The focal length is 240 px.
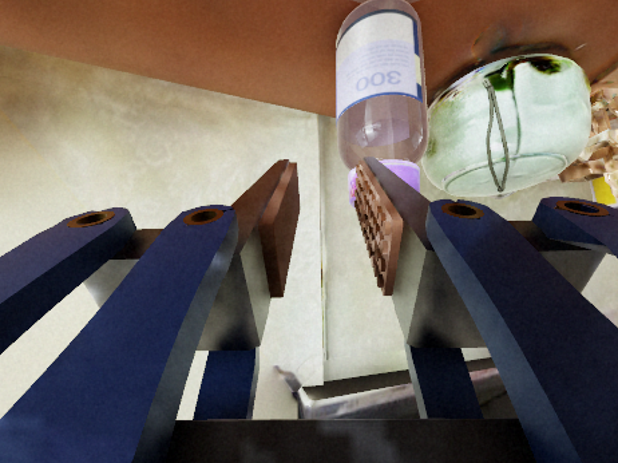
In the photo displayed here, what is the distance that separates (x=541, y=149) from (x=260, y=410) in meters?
0.34

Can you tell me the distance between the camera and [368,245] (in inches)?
2.76

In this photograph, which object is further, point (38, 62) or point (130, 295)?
point (38, 62)

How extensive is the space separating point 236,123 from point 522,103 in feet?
0.88

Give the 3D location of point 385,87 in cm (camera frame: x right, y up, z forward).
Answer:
(4.7, 8.6, 14.2)

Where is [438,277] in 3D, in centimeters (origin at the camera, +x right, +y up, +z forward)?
(2.1, -0.7, 3.8)

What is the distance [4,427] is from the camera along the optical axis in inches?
0.60

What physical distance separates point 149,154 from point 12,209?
0.374 ft

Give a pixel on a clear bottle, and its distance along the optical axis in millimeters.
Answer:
(385, 44), 146 millimeters

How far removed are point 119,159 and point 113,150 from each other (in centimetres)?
1.1

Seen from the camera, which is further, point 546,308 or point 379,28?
point 379,28

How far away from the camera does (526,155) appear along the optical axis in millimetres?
186

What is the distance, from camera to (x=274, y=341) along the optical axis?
25.5 centimetres

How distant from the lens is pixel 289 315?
10.38 inches

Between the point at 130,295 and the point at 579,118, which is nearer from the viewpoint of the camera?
the point at 130,295

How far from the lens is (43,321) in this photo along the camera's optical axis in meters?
0.21

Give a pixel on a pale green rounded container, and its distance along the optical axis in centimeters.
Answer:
(553,97), 17.0 centimeters

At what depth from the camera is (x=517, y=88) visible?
0.18 m

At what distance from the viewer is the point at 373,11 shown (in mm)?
151
